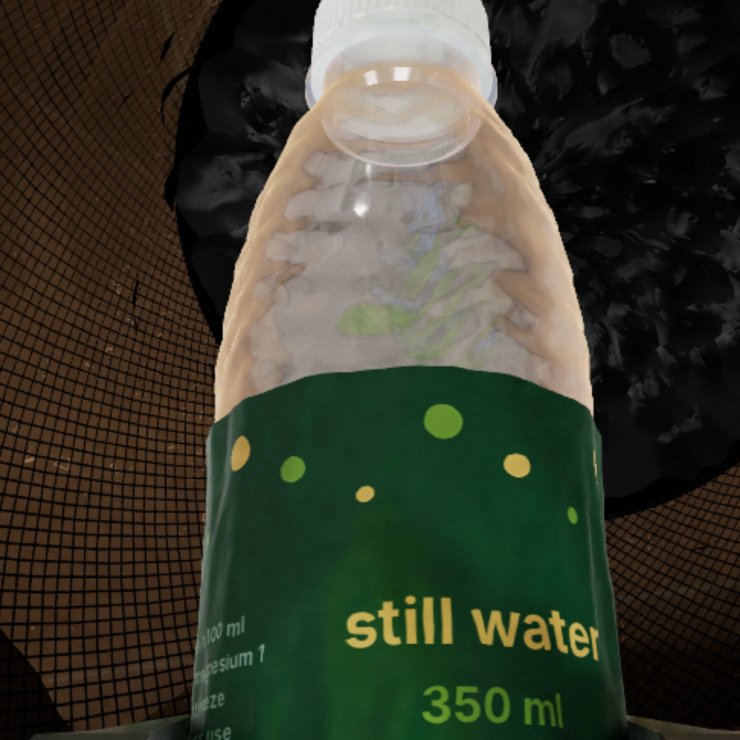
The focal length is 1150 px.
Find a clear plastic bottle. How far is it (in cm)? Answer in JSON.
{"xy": [354, 565], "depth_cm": 12.9}
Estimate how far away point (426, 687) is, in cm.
12.2
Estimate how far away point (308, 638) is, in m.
0.128
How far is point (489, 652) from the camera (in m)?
0.124
